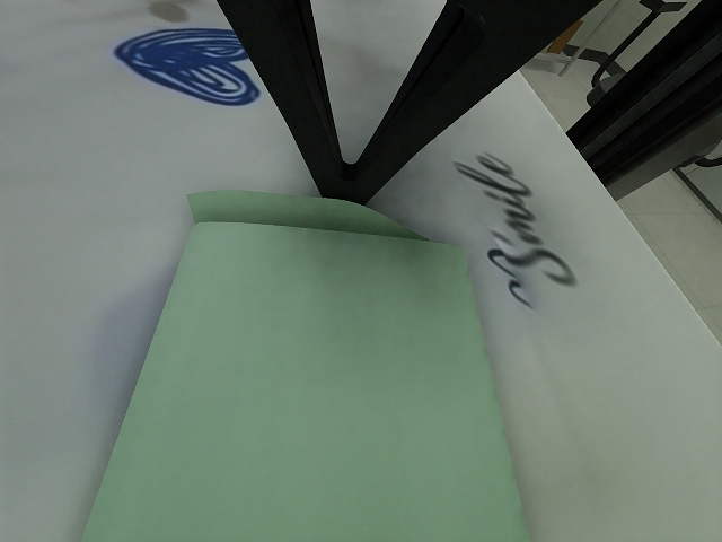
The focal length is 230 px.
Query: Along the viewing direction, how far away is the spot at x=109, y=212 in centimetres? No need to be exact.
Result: The spot at x=109, y=212 sits 9 cm from the camera.
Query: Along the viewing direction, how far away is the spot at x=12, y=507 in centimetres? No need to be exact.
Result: The spot at x=12, y=507 sits 5 cm from the camera.
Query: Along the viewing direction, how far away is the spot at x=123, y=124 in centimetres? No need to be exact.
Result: The spot at x=123, y=124 sits 10 cm from the camera.
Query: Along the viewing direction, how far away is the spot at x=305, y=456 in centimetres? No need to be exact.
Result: The spot at x=305, y=456 sits 6 cm from the camera.
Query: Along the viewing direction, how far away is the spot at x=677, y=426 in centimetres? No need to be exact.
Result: The spot at x=677, y=426 sits 9 cm from the camera.
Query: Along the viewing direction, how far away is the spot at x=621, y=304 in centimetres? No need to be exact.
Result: The spot at x=621, y=304 sits 11 cm from the camera.
